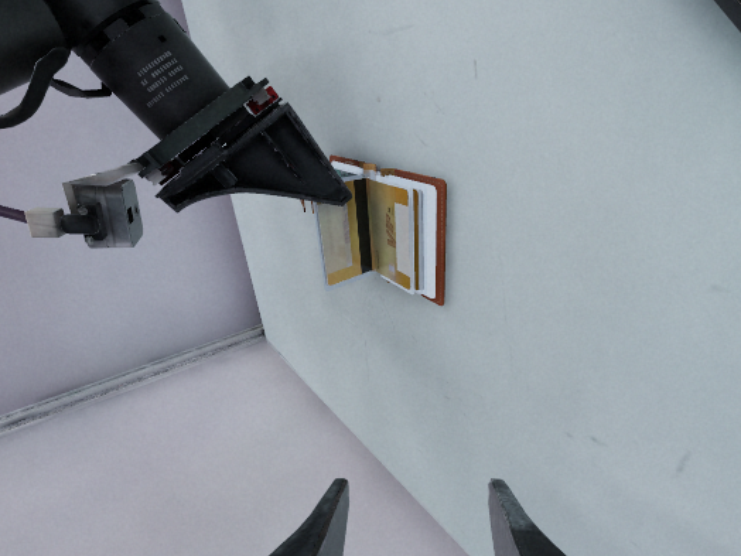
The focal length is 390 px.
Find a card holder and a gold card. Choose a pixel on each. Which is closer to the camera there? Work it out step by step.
Card holder: at (430, 235), depth ≈ 30.4 cm
Gold card: at (386, 249), depth ≈ 34.3 cm
Depths: 30.4 < 34.3
Closer to the camera: card holder
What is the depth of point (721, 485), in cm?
19.6
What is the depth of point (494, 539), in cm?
14.2
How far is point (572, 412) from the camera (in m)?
0.256
